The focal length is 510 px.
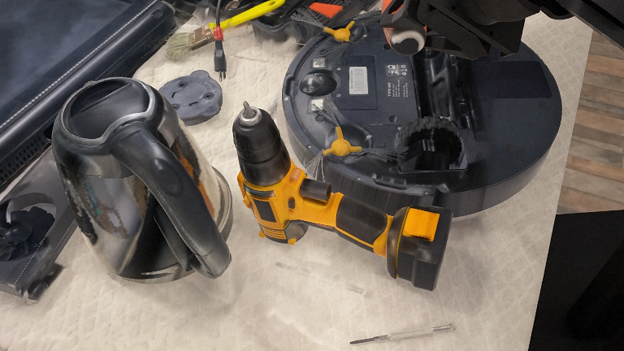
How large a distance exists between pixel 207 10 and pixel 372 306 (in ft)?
1.76

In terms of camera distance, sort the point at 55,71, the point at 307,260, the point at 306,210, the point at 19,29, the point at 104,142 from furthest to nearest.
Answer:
the point at 19,29 > the point at 55,71 > the point at 307,260 > the point at 306,210 > the point at 104,142

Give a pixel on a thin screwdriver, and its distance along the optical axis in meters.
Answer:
(377, 339), 0.483 meters

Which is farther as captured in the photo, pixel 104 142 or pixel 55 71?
pixel 55 71

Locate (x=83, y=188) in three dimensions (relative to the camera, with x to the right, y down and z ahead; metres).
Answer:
(-0.198, 0.011, 0.442)

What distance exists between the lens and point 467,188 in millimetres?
525

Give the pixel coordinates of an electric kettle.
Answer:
(123, 170)

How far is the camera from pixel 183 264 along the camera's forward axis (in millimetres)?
512

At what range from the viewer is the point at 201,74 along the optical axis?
0.73 m

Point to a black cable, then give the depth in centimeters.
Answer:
(219, 37), 74.5 centimeters

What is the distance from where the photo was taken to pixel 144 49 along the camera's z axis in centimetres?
76.3

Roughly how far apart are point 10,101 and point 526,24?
2.427ft

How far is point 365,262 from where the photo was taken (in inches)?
21.31

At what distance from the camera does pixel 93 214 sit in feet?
1.51

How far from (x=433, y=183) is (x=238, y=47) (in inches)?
16.12

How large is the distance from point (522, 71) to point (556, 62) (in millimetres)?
142

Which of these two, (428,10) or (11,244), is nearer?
(428,10)

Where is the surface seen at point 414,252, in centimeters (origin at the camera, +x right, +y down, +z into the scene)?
(9.5, 7.1, 47.1)

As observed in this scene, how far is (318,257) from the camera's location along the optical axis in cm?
54.8

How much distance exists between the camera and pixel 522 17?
1.147ft

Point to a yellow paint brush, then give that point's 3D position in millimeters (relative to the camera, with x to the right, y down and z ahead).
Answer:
[192, 40], at (-181, -206, 775)
